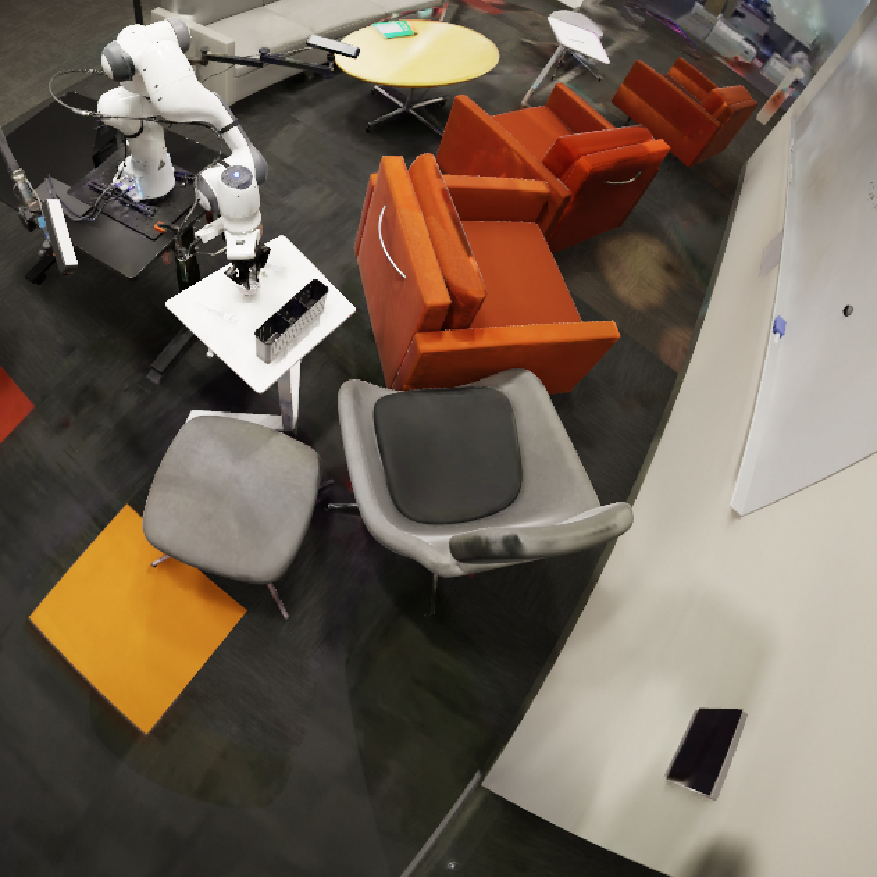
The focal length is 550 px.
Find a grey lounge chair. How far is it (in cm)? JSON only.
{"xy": [487, 471], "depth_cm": 179.3}
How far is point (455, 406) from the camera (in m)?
1.840
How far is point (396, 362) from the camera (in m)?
1.941
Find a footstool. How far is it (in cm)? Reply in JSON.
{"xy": [223, 481], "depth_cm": 156.7}
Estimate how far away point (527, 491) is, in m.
1.782
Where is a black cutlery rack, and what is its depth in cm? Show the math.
Location: (280, 318)
Endpoints: (255, 352), (326, 285)
Apparent size = sqrt((326 - 255)^2 + (352 - 285)^2) = 98 px
Actual size: about 27.9 cm
Distance = focal length * actual size / apparent size = 550 * 27.9 / 98 = 156.6 cm
